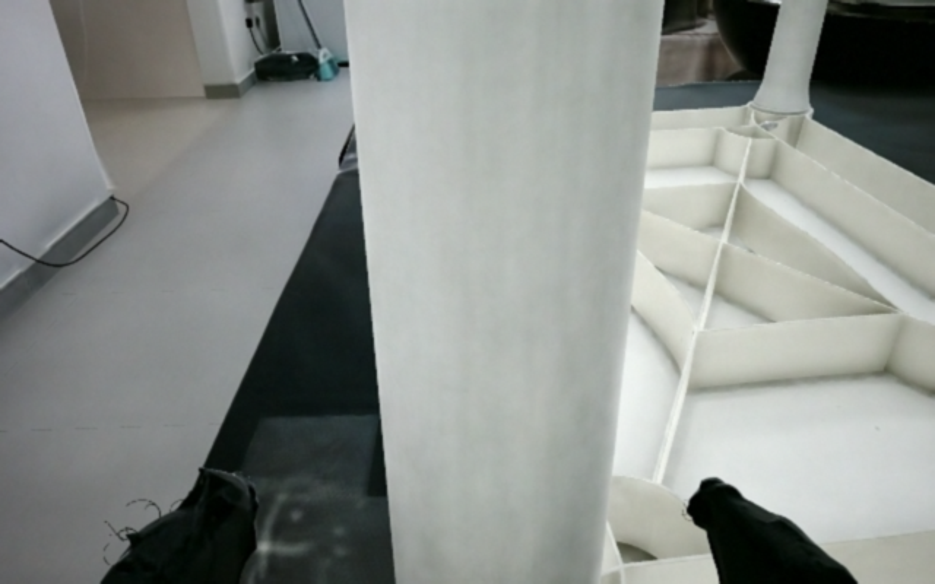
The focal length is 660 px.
<question>In the left-right direction, how far is the spot at pixel (x=338, y=313) from the fingers? [centimetres] Tell me briefly.</question>
<answer>It's 8.4 cm to the left.</answer>
<question>In the left-right direction, how far is the spot at pixel (x=326, y=428) from the fingers? [centimetres] Tell me briefly.</question>
<answer>It's 7.2 cm to the left.</answer>
<question>In the left-right direction, how far is the spot at pixel (x=668, y=549) from the fingers? [centimetres] Tell me briefly.</question>
<answer>It's 7.4 cm to the right.</answer>
